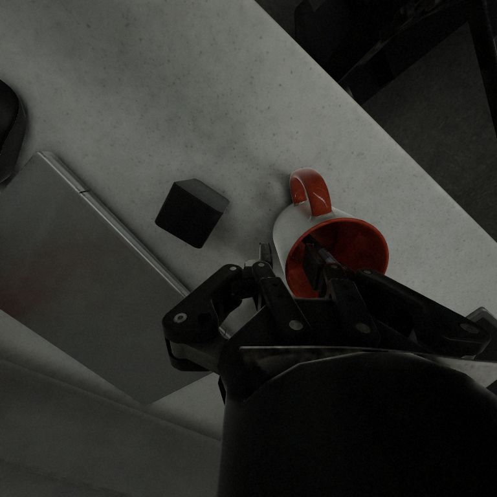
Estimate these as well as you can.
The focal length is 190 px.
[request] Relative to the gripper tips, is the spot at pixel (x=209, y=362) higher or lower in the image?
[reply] Lower
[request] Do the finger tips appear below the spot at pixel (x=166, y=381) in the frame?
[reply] No
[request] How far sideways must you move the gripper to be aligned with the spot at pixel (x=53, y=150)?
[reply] 251 millimeters left
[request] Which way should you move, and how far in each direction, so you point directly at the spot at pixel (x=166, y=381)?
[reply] 174 millimeters left; 265 millimeters down
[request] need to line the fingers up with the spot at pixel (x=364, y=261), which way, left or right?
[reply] Right
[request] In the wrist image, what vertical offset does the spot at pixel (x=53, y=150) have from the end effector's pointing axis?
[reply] 88 millimeters up
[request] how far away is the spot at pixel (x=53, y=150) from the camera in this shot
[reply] 212 millimeters
